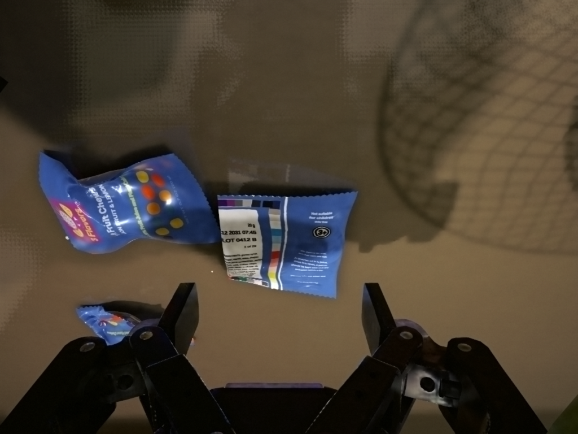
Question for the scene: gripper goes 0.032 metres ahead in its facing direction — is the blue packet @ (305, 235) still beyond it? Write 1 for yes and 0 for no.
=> 0
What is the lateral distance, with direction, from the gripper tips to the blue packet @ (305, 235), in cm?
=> 1.3 to the right
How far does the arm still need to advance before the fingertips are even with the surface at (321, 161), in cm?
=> 1.5
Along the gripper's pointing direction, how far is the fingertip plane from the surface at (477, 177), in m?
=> 0.016
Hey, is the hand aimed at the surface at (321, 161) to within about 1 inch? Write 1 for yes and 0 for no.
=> 0
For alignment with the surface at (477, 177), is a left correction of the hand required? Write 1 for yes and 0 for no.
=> 0
